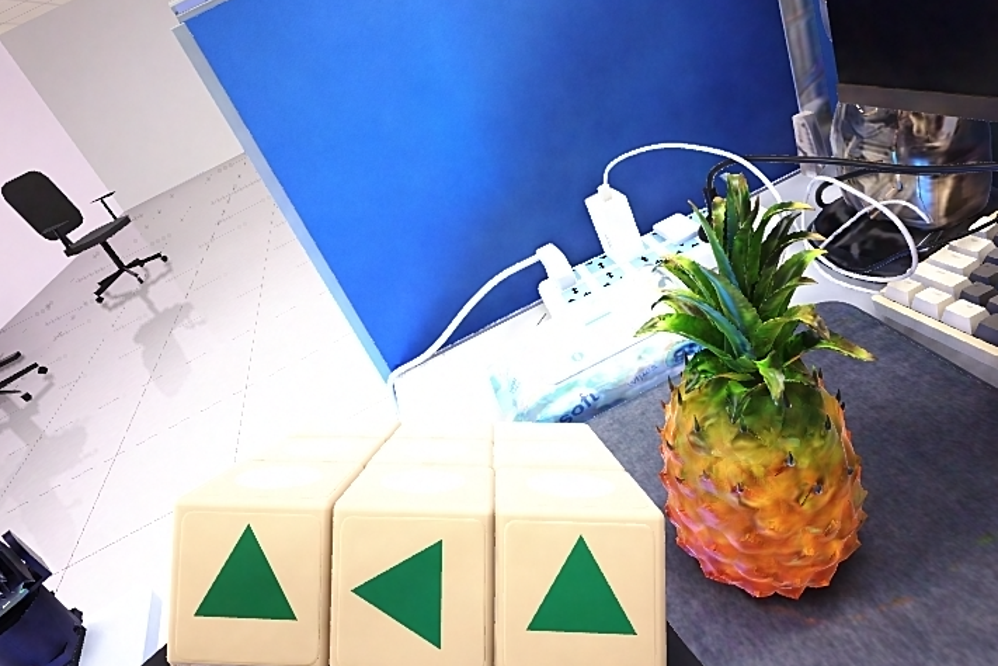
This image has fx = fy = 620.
Input: Is the pineapple near (769,505) less than 44 cm from the gripper's fingertips?
Output: yes
